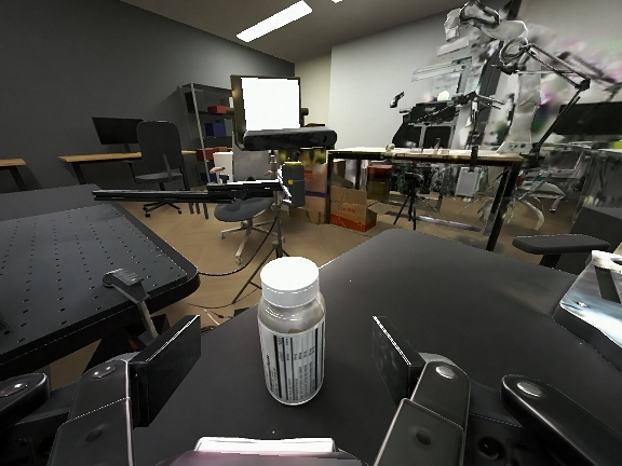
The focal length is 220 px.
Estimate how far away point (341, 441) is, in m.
0.148
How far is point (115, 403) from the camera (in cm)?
4.7
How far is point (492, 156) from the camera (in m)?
1.447
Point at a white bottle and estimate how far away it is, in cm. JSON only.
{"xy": [286, 330], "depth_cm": 13.7}
